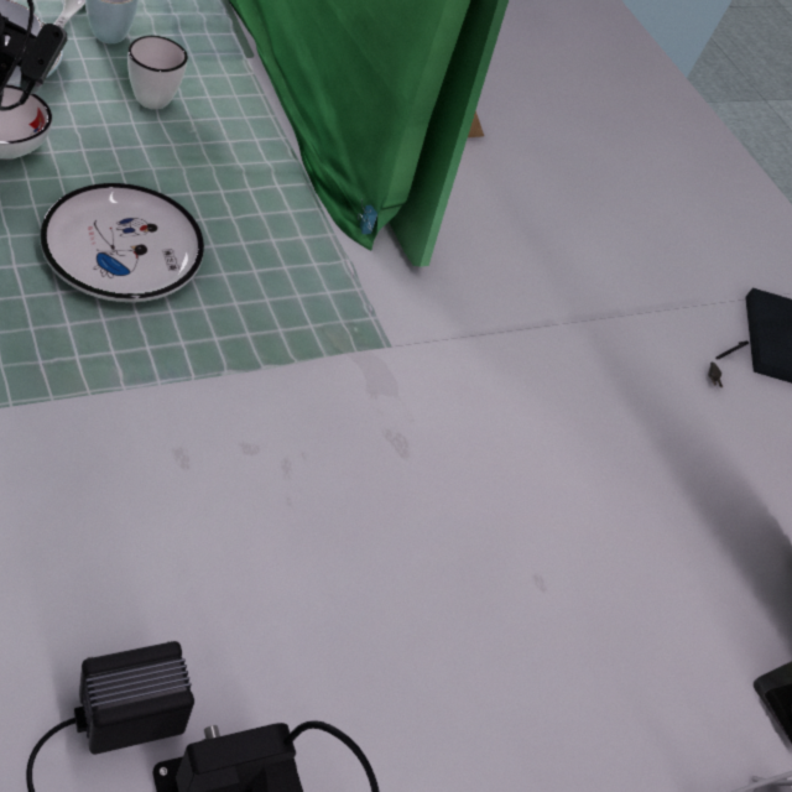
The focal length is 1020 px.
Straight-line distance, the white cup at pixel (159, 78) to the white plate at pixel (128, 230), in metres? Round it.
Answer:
0.2 meters
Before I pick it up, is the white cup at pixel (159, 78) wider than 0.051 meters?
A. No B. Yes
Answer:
B
